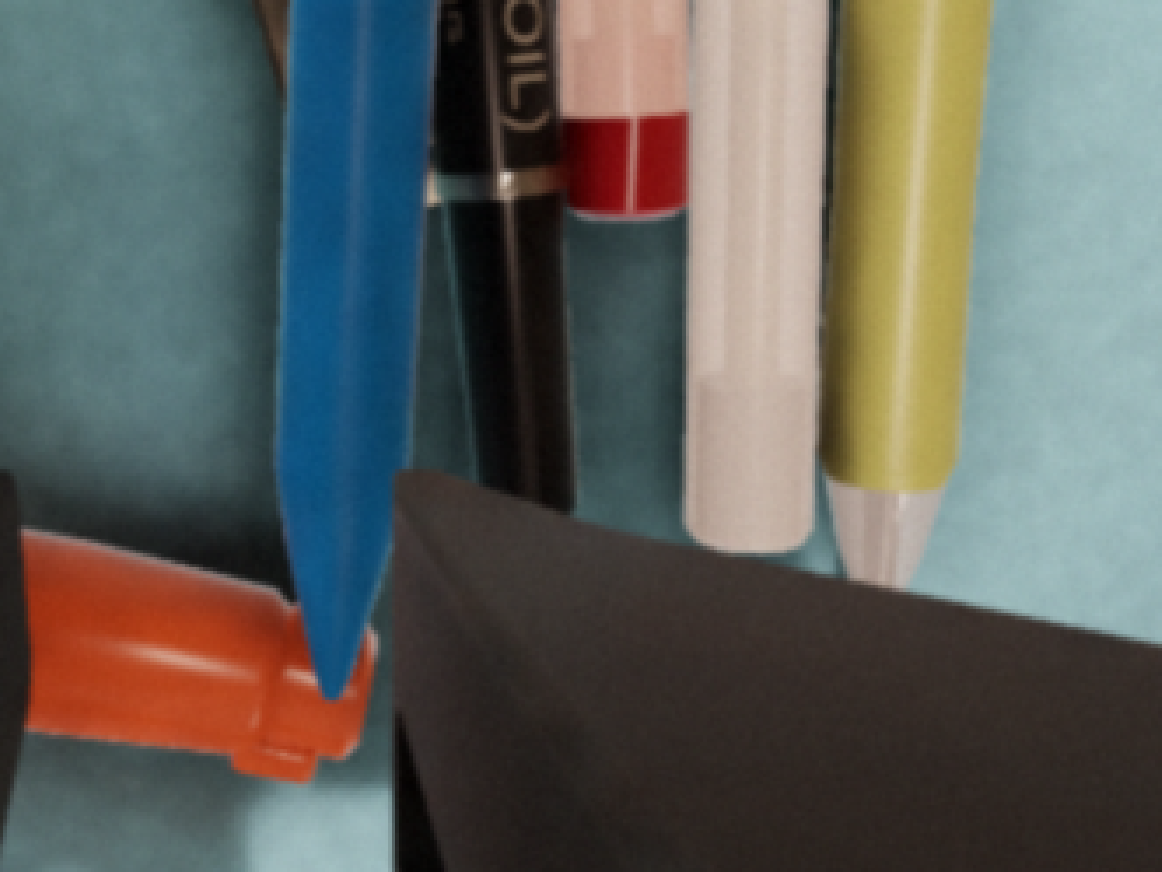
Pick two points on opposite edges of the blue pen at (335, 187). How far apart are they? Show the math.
Actual size ≈ 1.0 cm
Endpoints: (284, 185), (426, 192)
Size in pixels = sqrt((426 - 284)^2 + (192 - 185)^2) = 142 px
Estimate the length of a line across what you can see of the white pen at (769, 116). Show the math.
Actual size ≈ 1.0 cm
Endpoints: (690, 114), (825, 118)
Size in pixels = sqrt((825 - 690)^2 + (118 - 114)^2) = 135 px
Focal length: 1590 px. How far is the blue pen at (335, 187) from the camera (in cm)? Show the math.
Depth = focal length * actual size / size in pixels = 1590 * 1.0 / 142 = 11.2 cm
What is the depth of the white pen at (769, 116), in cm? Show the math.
Depth = focal length * actual size / size in pixels = 1590 * 1.0 / 135 = 11.8 cm
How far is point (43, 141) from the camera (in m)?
0.131
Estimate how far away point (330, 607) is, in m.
0.122
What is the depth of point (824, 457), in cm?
12.8
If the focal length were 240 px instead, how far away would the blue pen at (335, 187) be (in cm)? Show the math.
Depth = focal length * actual size / size in pixels = 240 * 1.0 / 142 = 1.7 cm
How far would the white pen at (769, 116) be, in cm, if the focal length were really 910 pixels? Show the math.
Depth = focal length * actual size / size in pixels = 910 * 1.0 / 135 = 6.7 cm
